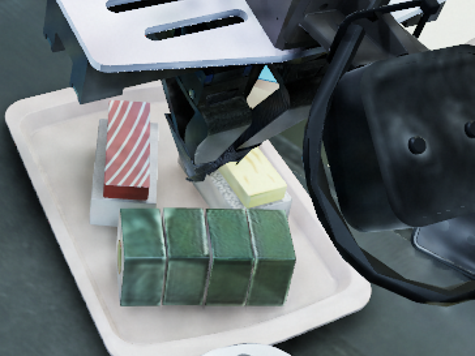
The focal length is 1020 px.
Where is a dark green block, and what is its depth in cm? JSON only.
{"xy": [132, 275], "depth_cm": 51.8}
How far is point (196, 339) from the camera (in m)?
0.508
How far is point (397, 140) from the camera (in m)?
0.281
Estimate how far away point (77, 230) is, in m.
0.575
